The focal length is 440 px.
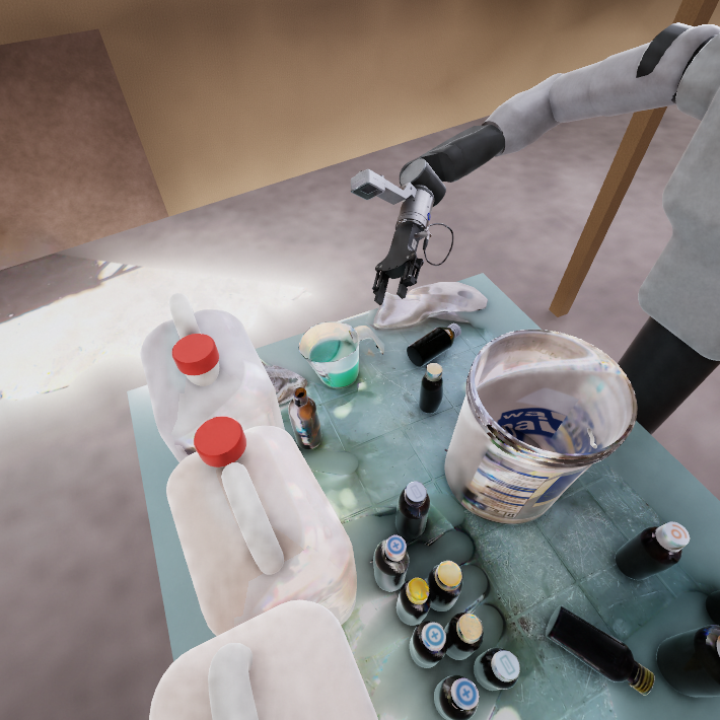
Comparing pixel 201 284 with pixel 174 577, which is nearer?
pixel 174 577

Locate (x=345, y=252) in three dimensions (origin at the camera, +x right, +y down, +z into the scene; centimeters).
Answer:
(-8.0, -57.4, 237.4)

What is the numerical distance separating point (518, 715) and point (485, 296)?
0.766 meters

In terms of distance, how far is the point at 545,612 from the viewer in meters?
0.608

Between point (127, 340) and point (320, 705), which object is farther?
point (127, 340)

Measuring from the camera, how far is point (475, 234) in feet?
8.094

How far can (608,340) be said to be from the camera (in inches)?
76.62

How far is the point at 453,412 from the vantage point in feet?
2.700

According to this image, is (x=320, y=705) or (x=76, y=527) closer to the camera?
(x=320, y=705)

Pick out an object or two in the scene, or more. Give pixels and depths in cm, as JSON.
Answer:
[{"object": "dark brown bottle", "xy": [405, 518], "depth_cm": 61.8}, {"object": "dark glass bottle", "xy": [443, 340], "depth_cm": 88.2}]

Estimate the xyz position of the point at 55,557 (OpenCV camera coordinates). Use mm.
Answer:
(-948, 613, 1364)

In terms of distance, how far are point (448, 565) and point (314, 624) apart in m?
0.263

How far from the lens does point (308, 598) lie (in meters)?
0.417

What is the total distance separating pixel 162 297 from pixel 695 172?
209.2 cm

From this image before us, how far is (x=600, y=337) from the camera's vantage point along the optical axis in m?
1.958

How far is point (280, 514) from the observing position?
0.412 metres

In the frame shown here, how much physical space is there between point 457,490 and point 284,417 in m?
0.332

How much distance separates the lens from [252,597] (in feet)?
1.278
